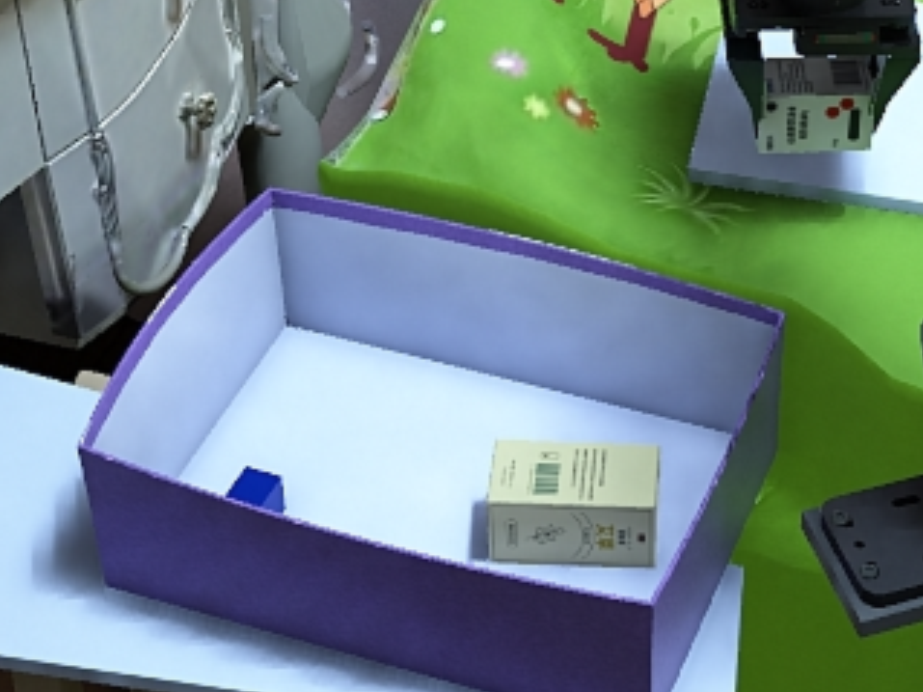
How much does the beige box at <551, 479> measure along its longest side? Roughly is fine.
My estimate is 0.1 m.

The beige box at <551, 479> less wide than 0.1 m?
Yes

